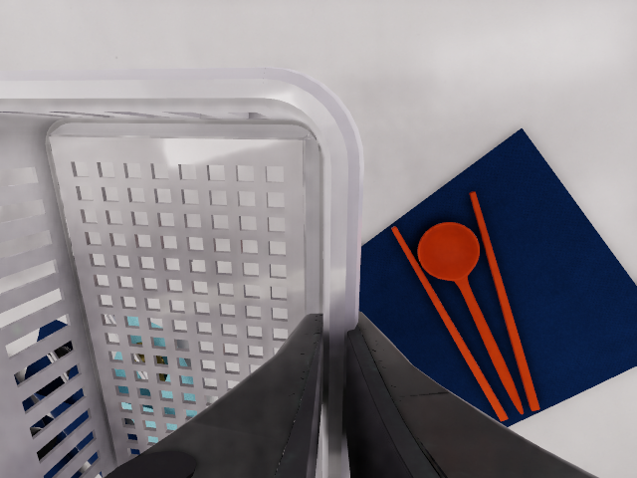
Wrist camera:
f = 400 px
- Now find how far the orange chopstick located at [508, 310] is from the small white basket located at [232, 131].
- roughly 10.2 inches
- I need to know: is the small white basket located at [232, 131] over 5.8 inches from the camera?
- no
- Distance of the orange spoon located at [452, 243] from the lens?
- roughly 11.4 inches
- Is the orange chopstick located at [508, 310] nearer than 6 inches to the camera or not?
- no
- Distance from camera to the surface at [514, 428]: does it exceed 6 inches?
- yes
- In terms of distance from the camera, does the surface at [608, 37] exceed the surface at [564, 431]?
- no
